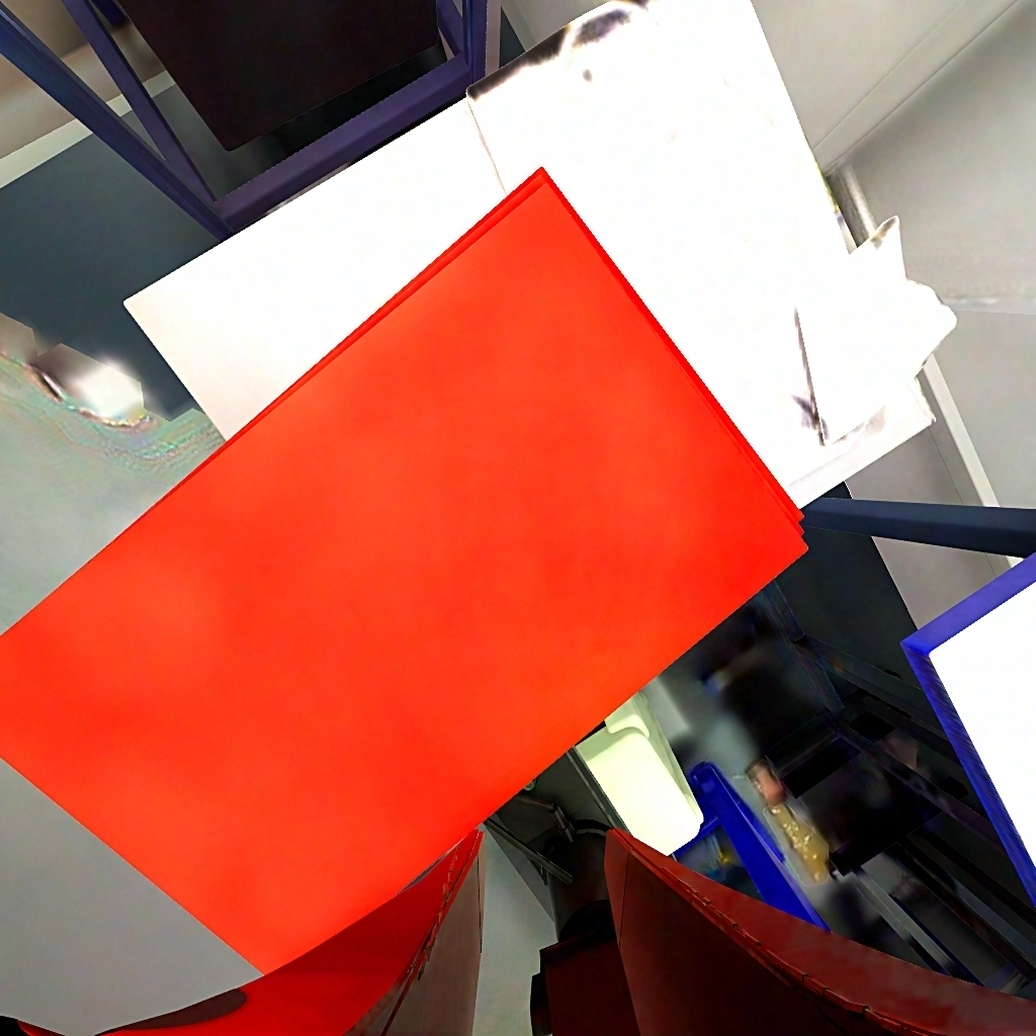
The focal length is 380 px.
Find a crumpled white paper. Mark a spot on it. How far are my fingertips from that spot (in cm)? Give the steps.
Where the fingertips would meet: at (544, 821), depth ≈ 8.8 cm
Crumpled white paper: at (875, 360), depth ≈ 36.8 cm
Forward = object depth - fingertip depth = 36.8 - 8.8 = 28.0 cm
Right of the fingertips ≈ 33.7 cm
Down from the fingertips ≈ -22.0 cm
Distance = √(forward² + right² + down²) = √(28.0² + 33.7² + (-22.0)²) = 49.0 cm
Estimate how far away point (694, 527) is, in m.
0.20
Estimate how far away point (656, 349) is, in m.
0.19
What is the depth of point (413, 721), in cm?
19.8
